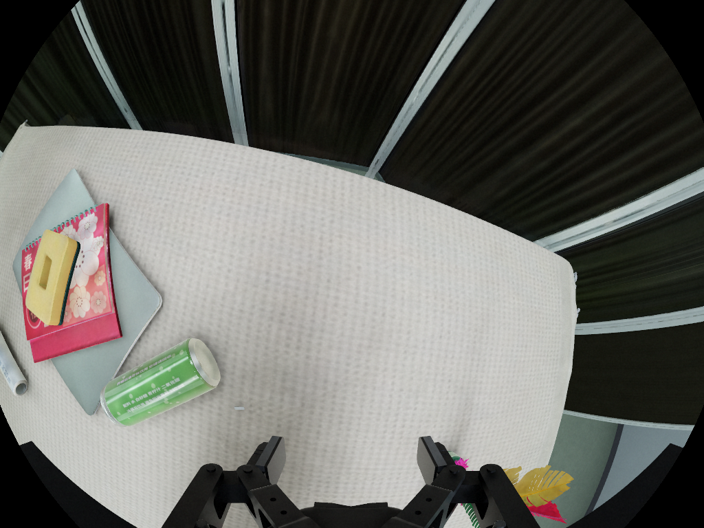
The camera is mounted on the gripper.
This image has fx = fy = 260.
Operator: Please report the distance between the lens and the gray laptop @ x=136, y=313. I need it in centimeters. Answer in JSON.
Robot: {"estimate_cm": 22.1}
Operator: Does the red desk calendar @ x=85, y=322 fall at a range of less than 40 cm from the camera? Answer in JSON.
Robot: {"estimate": true}
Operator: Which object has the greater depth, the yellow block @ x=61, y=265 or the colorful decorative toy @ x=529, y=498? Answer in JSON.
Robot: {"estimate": "yellow block"}
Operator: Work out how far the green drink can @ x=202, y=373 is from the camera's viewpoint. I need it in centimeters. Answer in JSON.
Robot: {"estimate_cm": 19.5}
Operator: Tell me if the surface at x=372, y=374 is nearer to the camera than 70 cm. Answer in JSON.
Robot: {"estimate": true}
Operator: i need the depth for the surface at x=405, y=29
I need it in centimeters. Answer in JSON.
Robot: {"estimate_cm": 44.4}
